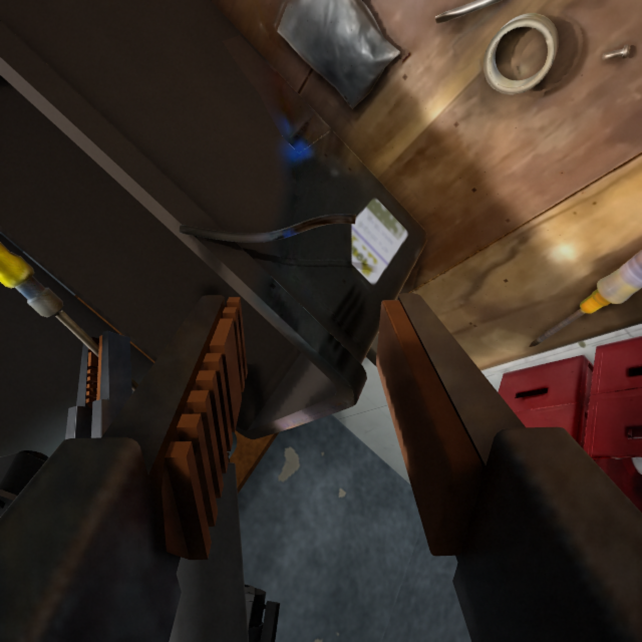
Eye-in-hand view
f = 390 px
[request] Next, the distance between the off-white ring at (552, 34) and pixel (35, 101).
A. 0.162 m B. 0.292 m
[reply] B
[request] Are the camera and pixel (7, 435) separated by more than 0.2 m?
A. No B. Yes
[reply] B
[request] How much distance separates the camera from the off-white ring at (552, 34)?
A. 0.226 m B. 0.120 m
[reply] A
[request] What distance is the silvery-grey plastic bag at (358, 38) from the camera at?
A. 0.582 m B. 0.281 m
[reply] B
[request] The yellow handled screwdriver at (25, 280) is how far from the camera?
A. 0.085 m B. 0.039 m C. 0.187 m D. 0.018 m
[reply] C
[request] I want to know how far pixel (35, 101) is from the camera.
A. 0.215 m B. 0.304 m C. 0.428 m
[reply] A
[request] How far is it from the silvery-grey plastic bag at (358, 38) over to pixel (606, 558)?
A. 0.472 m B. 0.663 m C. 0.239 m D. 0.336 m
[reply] D
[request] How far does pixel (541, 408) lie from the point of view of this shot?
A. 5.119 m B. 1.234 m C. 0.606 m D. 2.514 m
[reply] B
